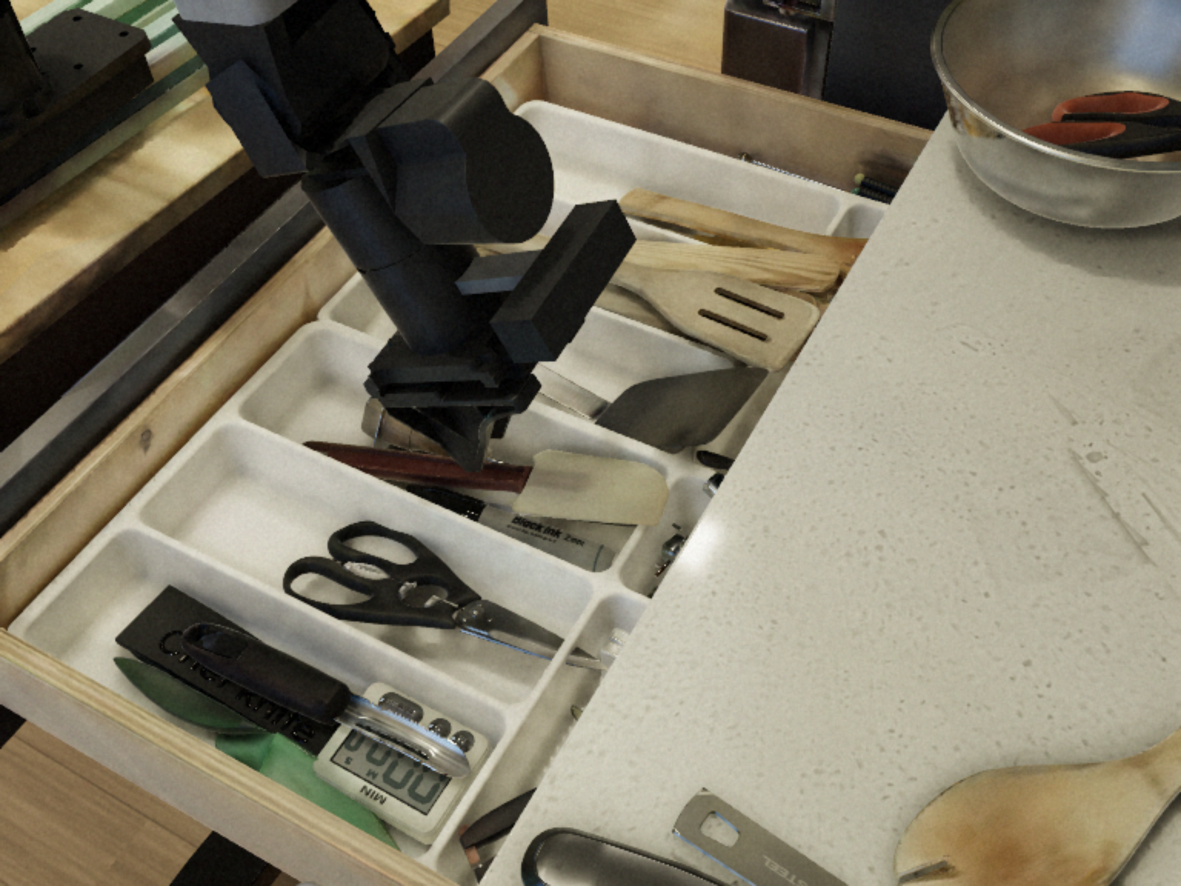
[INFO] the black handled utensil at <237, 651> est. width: 2.4 centimetres.
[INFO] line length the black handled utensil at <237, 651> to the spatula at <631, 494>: 23.8 centimetres.
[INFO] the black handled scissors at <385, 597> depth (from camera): 68.9 centimetres.
